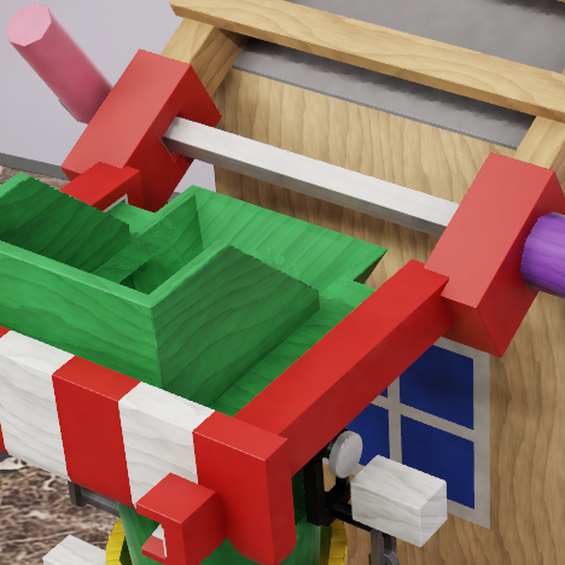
**is the bracket at (504,192) further away than 81 centimetres from cam
Write 1 for yes and 0 for no.**
0

**Compare the depth of the pink peg at (77,93) and the cross bar at (117,436). Which is farther?**
The pink peg

**From where this photo was taken, how far away is the spot at (159,372) (cm)? A rough figure will do.**
43 centimetres

**Compared with the spot at (13,432), is the spot at (384,258) farther from the camera? Write 1 for yes and 0 for no.**
1

**How far back from the lens is the spot at (94,362) (cm)? A rough figure will do.**
44 centimetres

**The spot at (408,351) — depth (cm)? A rough figure will do.**
47 centimetres

**which one is more distant the spot at (372,394) or the spot at (366,144)**
The spot at (366,144)

